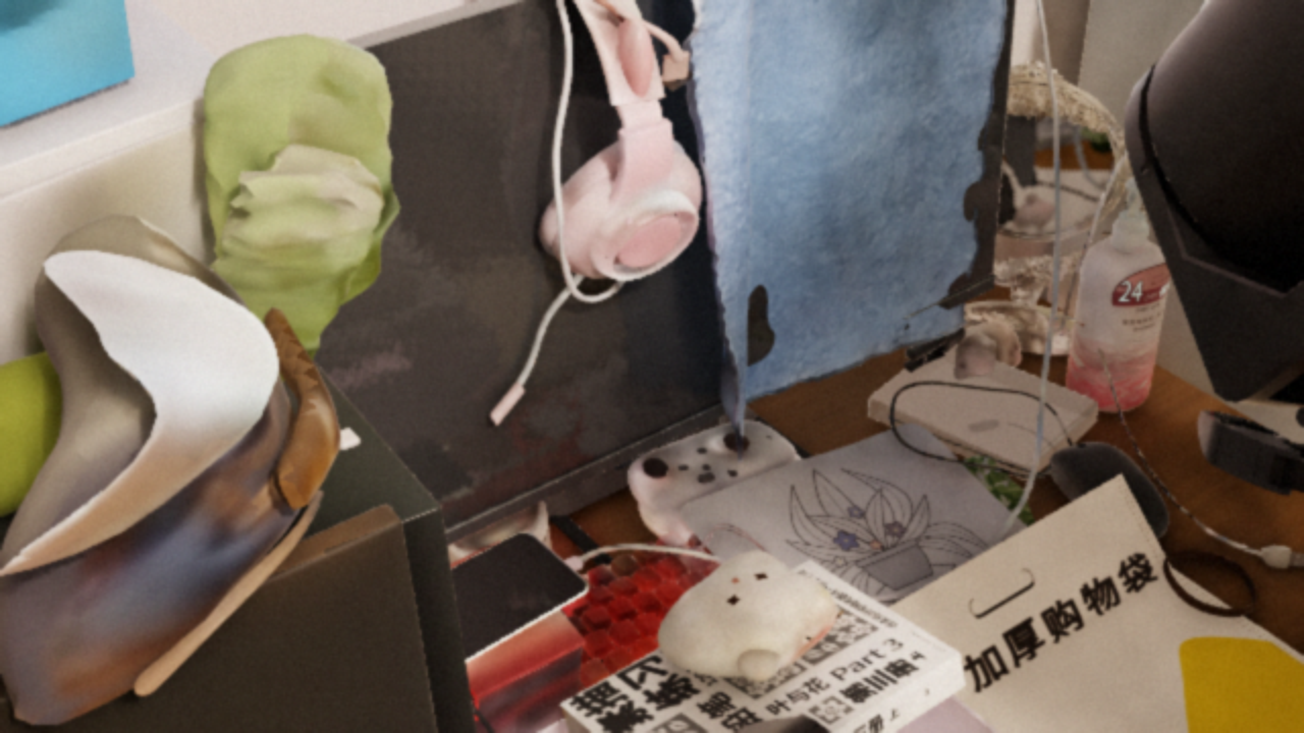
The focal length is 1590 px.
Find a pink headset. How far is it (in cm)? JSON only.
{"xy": [602, 229], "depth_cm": 90.5}
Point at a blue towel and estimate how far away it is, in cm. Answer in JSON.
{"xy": [834, 294], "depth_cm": 111.6}
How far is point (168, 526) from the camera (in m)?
0.492
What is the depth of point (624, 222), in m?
0.900
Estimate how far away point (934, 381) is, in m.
1.224
